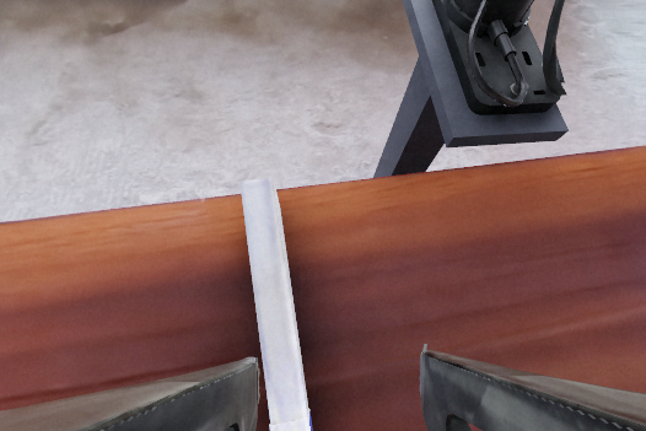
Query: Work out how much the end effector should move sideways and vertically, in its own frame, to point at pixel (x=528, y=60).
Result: 0.154 meters to the right, 0.166 meters up.
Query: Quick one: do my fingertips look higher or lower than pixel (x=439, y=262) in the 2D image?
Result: Lower.
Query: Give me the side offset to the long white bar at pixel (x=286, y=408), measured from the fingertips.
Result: 0.022 meters to the left.
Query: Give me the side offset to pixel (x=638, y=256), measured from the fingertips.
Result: 0.192 meters to the right.
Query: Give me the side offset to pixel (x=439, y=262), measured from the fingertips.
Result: 0.061 meters to the right.
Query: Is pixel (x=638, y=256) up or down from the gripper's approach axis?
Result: Up.
